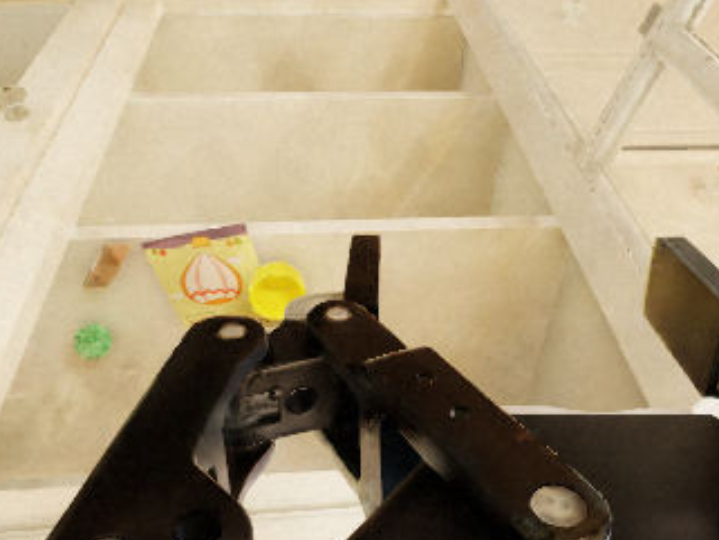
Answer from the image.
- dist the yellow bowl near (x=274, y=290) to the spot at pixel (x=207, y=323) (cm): 57
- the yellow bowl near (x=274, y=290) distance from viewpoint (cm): 68
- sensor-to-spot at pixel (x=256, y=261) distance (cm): 66
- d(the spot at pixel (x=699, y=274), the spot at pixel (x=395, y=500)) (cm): 9
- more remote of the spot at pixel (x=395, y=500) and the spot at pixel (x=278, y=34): spot at pixel (x=278, y=34)
